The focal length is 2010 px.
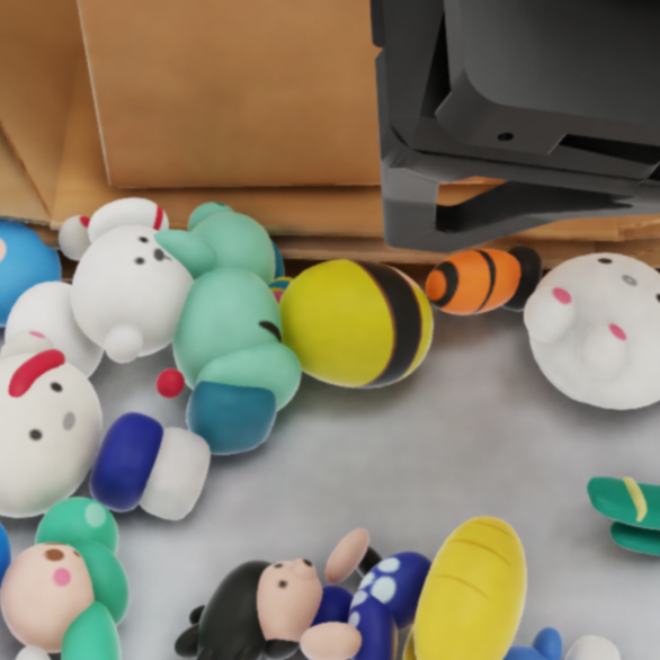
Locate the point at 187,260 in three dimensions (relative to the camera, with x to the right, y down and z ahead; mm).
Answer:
(-36, -17, 506)

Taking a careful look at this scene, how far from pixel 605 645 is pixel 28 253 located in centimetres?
18.5

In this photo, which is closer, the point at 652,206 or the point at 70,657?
the point at 652,206

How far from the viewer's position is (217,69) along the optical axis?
0.50 metres

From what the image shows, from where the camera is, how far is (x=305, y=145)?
0.53 meters

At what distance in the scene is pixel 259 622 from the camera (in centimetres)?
44.9

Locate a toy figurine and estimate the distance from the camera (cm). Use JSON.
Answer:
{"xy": [243, 631], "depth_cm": 44.8}

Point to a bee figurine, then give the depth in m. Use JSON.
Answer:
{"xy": [376, 311], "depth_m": 0.498}

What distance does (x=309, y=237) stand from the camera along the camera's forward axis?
1.762 ft

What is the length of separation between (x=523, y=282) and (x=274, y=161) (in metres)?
0.07

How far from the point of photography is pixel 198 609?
45.9cm

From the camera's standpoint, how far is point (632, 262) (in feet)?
1.69

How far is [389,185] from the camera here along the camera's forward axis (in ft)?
1.14

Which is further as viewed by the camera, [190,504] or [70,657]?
[190,504]

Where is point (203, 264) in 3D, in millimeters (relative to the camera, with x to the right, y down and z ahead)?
(-32, -17, 507)

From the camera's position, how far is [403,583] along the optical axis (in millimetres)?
445

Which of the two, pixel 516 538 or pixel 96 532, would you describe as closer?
pixel 516 538

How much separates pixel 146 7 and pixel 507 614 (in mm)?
172

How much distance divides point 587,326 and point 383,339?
51 millimetres
